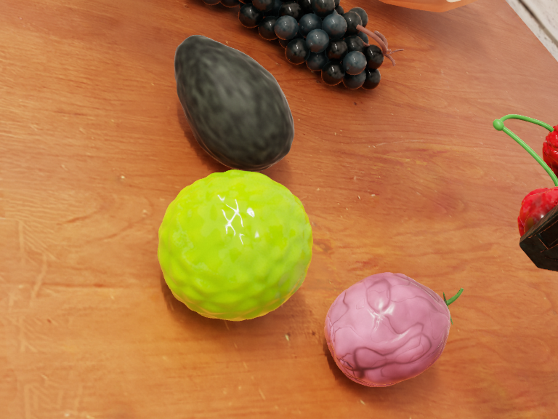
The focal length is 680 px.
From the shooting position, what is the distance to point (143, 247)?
34.0cm

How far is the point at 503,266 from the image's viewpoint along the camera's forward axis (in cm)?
48.3

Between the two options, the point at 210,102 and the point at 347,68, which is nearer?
the point at 210,102

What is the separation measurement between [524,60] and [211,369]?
64.3 cm

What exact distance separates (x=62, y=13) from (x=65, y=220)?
0.180 m

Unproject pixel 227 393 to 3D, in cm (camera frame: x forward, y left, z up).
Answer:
(30.6, 2.3, -8.3)

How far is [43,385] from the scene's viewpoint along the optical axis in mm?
268

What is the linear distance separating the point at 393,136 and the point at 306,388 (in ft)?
0.869

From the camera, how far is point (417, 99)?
0.602 metres

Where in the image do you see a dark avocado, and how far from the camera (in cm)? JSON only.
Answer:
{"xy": [240, 137], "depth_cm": 37.6}

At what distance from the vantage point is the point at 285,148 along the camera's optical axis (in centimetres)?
39.2

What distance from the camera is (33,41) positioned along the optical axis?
409 mm

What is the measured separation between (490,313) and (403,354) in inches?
5.87

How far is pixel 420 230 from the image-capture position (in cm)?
46.5

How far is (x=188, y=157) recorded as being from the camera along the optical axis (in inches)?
15.89

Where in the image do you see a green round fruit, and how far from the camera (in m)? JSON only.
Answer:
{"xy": [242, 228], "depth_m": 0.284}

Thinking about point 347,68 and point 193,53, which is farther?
point 347,68

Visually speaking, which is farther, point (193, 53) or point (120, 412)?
point (193, 53)

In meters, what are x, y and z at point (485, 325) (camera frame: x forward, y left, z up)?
(0.428, -0.130, -0.073)

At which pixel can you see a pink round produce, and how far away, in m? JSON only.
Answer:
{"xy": [373, 312], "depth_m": 0.314}
